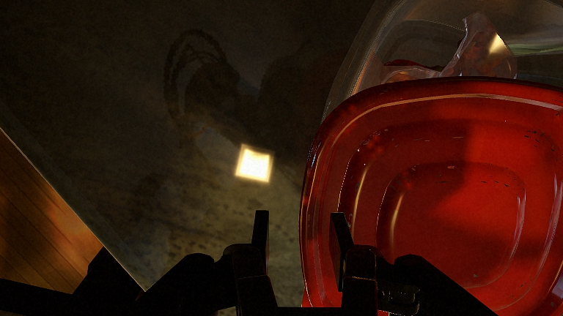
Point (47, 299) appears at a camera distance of 0.577 metres.
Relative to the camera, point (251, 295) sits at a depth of 0.143 metres.
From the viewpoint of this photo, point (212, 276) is 0.169 metres away.
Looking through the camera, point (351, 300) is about 0.141 metres away.
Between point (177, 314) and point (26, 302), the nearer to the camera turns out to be point (177, 314).
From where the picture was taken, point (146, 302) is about 0.145 metres away.
